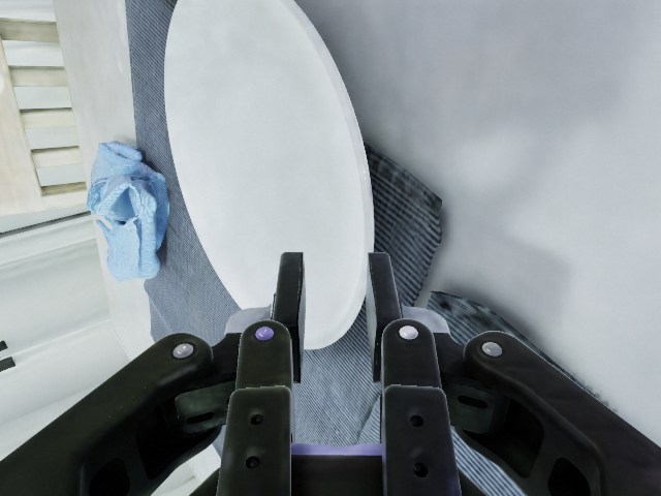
Question: Depth reading at the blue cloth at column 148, row 209? Answer in inches. Digits only.
Answer: 16.2

Question: Depth reading at point column 34, row 162? Answer in inches. Digits only.
Answer: 31.3

Question: Depth reading at point column 247, row 278? Answer in inches. Digits only.
Answer: 13.0

Question: Depth reading at point column 309, row 241? Answer in inches. Digits only.
Answer: 10.8

Question: Depth reading at point column 138, row 104? Answer in inches. Digits only.
Answer: 17.4

Question: Depth reading at point column 233, row 155? Answer in inches. Digits only.
Answer: 12.3

